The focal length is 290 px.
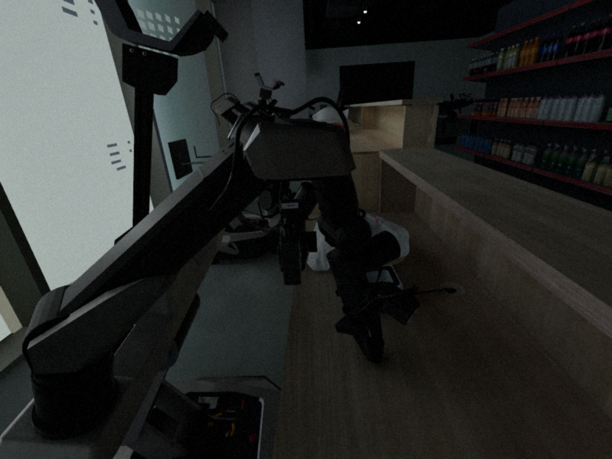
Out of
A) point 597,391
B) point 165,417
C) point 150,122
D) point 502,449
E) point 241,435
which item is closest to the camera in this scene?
point 502,449

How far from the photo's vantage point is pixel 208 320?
1.826 meters

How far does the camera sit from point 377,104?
5.049 ft

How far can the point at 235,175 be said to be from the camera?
31.5cm

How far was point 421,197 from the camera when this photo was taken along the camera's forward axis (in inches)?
46.20

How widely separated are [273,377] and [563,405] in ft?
3.902

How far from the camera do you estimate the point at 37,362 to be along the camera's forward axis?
29.8cm

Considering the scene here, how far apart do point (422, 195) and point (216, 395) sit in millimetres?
1096

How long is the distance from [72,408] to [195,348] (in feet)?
4.556

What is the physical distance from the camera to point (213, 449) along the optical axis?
90.5 centimetres

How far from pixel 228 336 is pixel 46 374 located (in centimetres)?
144.8

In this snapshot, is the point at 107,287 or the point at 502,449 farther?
the point at 502,449

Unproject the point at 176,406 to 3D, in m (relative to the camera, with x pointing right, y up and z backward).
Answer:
(-0.416, -0.570, -0.947)

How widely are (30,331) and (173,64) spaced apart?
0.462 m

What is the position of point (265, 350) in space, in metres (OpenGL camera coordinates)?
(-0.215, -0.644, -1.568)

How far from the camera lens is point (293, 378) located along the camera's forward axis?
0.520 meters

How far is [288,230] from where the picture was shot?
54.9 cm

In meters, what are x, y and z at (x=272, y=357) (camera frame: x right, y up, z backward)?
(-0.175, -0.660, -1.523)

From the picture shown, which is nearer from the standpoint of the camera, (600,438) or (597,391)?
(600,438)

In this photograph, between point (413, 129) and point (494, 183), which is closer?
point (494, 183)

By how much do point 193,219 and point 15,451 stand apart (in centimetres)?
33.8

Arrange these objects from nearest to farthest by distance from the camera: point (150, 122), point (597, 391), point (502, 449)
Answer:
1. point (502, 449)
2. point (597, 391)
3. point (150, 122)

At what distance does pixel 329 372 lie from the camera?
20.76 inches
